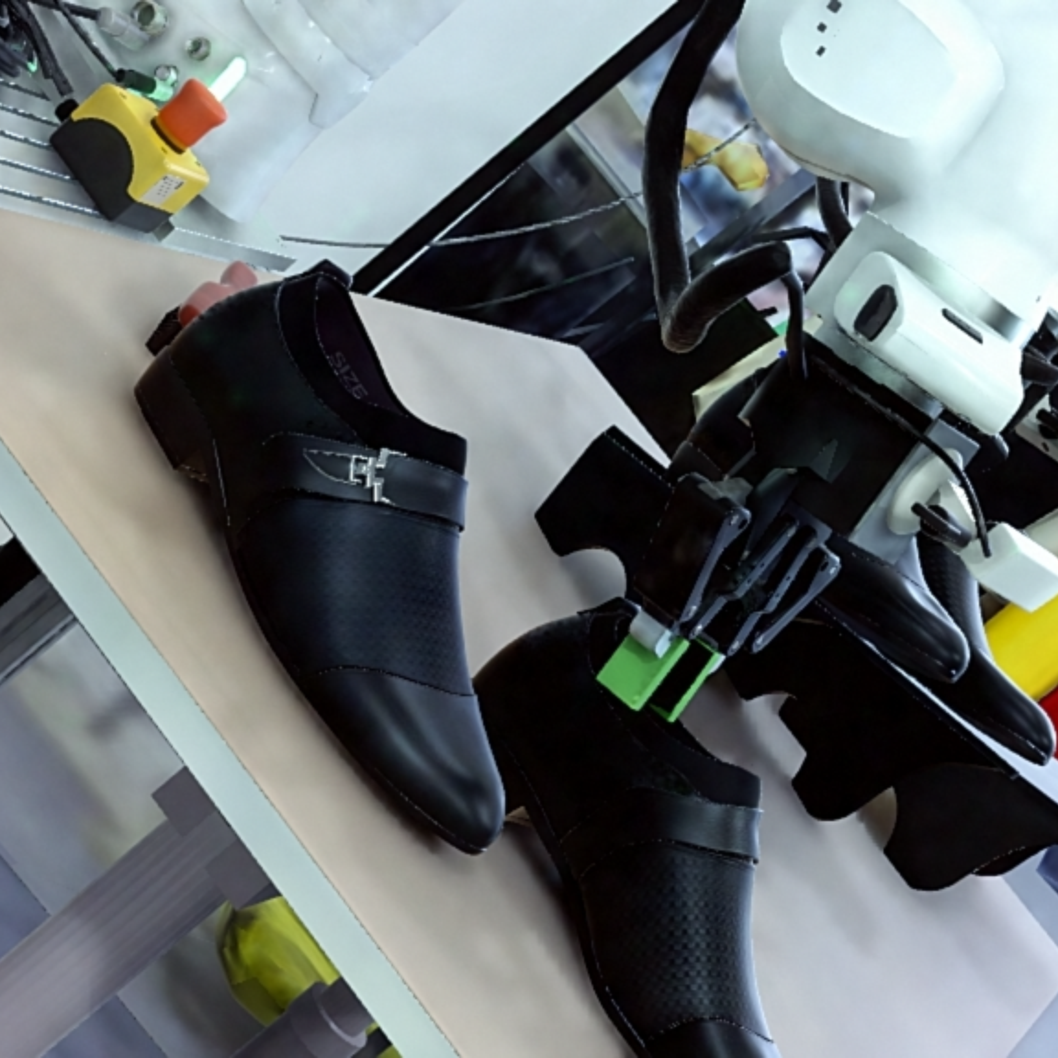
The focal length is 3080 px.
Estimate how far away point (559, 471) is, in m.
1.991
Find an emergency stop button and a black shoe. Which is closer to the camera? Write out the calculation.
Emergency stop button: at (146, 186), depth ≈ 205.6 cm
Black shoe: at (331, 574), depth ≈ 127.5 cm
Depths: 127.5 < 205.6
Answer: black shoe
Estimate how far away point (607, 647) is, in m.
1.347
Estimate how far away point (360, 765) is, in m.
1.253
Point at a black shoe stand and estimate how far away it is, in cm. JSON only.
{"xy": [886, 708], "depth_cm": 189.0}
